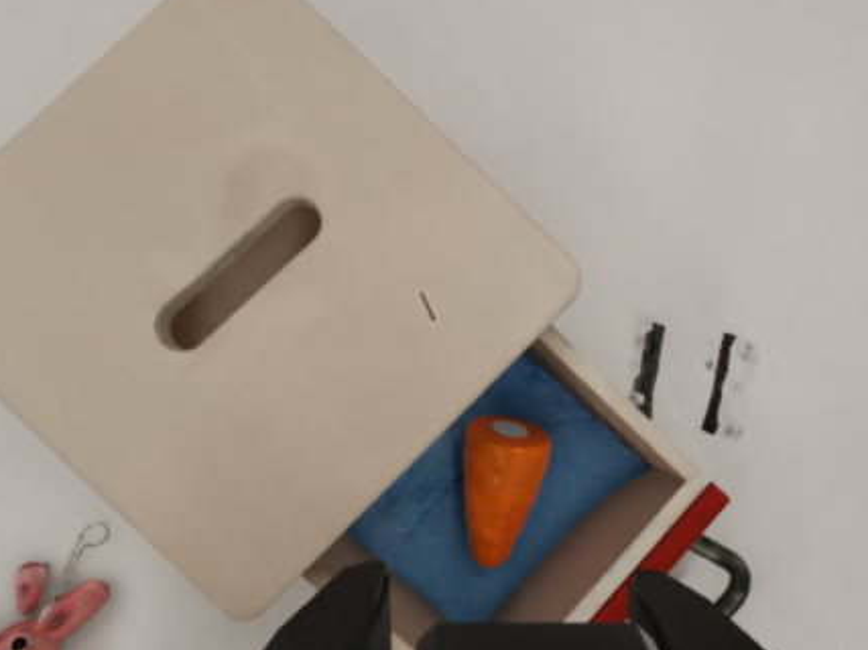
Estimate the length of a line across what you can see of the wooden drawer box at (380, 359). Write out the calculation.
Actual size ≈ 14.9 cm
Endpoints: (177, 570), (524, 212)
Size in the image = √((524 − 177)² + (570 − 212)²) = 499 px
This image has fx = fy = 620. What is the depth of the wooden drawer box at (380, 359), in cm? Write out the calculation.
Depth = focal length × actual size / size in the image = 620 × 14.9 / 499 = 18.5 cm
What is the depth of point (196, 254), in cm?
18.6
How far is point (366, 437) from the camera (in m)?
0.186
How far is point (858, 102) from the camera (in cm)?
31.9
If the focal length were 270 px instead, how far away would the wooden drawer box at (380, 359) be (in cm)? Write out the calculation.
Depth = focal length × actual size / size in the image = 270 × 14.9 / 499 = 8.1 cm
